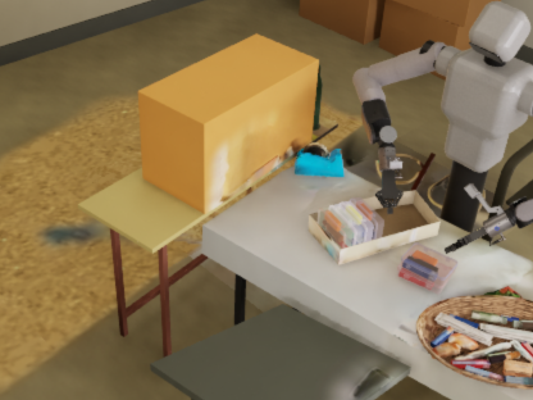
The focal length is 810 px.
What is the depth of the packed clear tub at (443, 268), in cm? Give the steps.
Real span ≈ 16.5 cm
Edge pixels: (405, 253), (452, 275)
Span in the image = √((452 − 405)² + (275 − 253)²) = 52 px
Depth = focal length × real span / span in the image = 810 × 16.5 / 52 = 257.0 cm
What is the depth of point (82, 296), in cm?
341.9
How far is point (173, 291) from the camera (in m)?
3.484
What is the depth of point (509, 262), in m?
2.743
